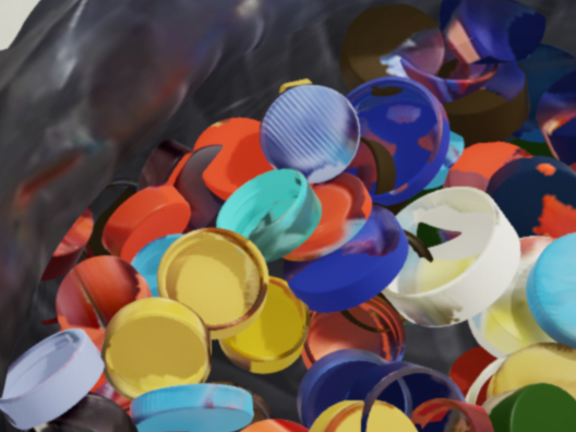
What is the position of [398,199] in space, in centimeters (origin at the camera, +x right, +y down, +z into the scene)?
(2.9, -0.4, 27.6)

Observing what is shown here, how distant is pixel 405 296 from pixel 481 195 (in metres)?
0.032

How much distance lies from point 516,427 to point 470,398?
2.2 centimetres

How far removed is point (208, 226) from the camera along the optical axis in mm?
275

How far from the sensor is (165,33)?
0.246 m

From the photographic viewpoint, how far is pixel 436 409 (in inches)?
9.66

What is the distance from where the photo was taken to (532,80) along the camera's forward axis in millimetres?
300

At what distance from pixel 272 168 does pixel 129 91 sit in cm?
5.5

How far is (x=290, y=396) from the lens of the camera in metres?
0.273

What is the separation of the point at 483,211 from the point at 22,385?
124 mm

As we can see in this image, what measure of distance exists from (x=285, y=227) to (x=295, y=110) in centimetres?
3.4

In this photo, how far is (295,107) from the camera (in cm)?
26.9

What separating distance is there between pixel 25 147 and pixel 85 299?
41mm

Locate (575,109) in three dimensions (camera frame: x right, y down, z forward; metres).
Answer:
(0.076, -0.028, 0.283)

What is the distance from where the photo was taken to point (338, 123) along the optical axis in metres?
0.272

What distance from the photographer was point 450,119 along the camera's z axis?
0.939 feet

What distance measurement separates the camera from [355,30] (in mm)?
293

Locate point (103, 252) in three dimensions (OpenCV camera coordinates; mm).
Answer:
(-52, 10, 287)
